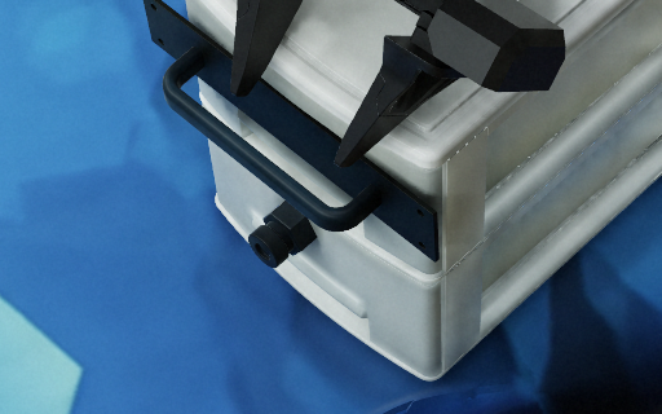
- the point at (424,22) camera depth (millimetres): 900
- which farther the point at (361,272) vs the point at (469,25): point at (361,272)
- the point at (610,224) depth (from camera) (millimetres): 1145
- the point at (286,331) range from camera (millimetres): 1116
- the point at (282,180) depth value (millimetres): 972
- the point at (622,65) observed depth (millimetres): 1061
